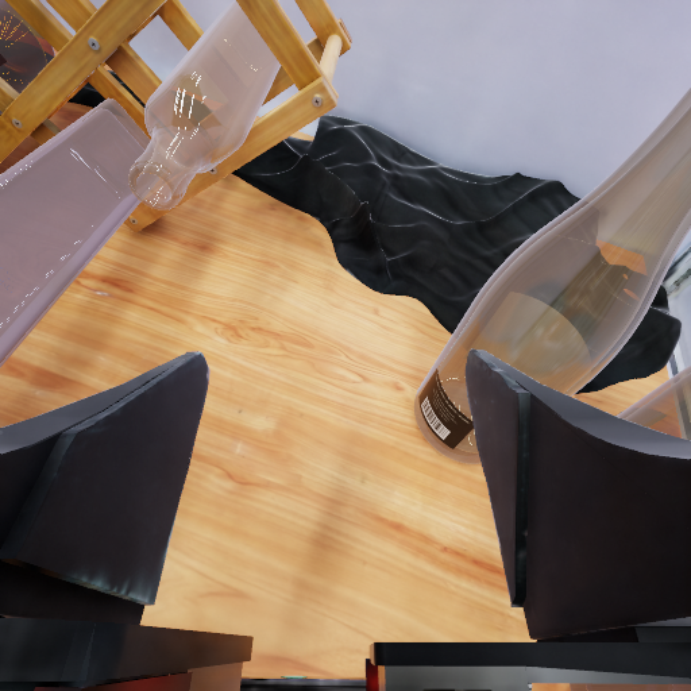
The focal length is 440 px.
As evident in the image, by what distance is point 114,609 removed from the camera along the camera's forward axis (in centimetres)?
10.0

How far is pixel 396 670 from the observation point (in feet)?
0.21

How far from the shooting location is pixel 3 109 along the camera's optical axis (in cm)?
34.2

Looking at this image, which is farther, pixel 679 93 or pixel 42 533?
pixel 679 93

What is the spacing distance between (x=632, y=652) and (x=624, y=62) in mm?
574

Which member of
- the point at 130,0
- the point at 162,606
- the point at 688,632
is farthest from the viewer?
the point at 130,0

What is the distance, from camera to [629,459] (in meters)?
0.07

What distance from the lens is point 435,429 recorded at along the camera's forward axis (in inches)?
12.75

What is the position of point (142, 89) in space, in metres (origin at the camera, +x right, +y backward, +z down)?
(-0.148, -0.321, -0.187)

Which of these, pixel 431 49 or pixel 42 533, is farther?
pixel 431 49

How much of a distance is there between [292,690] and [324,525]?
207 millimetres

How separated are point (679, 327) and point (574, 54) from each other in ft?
1.00

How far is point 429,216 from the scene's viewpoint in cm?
49.2

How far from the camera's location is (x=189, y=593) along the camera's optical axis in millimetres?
256

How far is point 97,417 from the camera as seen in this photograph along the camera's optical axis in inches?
3.52

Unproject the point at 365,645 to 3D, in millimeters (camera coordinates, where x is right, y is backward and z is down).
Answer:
(11, -257, 176)

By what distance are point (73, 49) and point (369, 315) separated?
0.29 m
